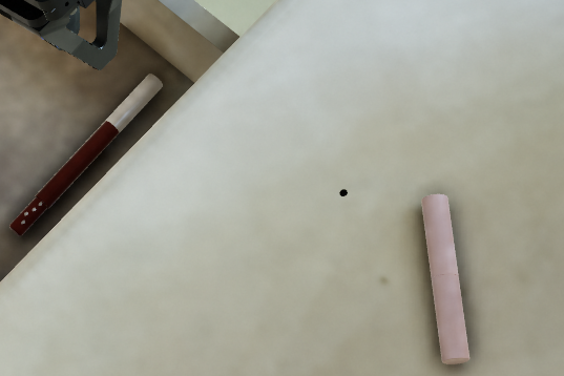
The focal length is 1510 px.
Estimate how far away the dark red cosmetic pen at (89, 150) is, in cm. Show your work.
Real size ≈ 13.0 cm
Opposite edges: (13, 232), (158, 77)
Apparent size = √((158 - 13)² + (232 - 77)²) = 212 px
Depth = focal length · real size / apparent size = 1510 · 13.0 / 212 = 92.6 cm
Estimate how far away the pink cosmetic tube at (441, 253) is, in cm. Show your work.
Real size ≈ 8.5 cm
Opposite edges: (434, 194), (456, 364)
Apparent size = √((456 - 434)² + (364 - 194)²) = 171 px
Depth = focal length · real size / apparent size = 1510 · 8.5 / 171 = 75.1 cm
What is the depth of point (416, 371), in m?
0.733
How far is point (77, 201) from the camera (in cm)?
90.9
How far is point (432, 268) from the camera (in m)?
0.743
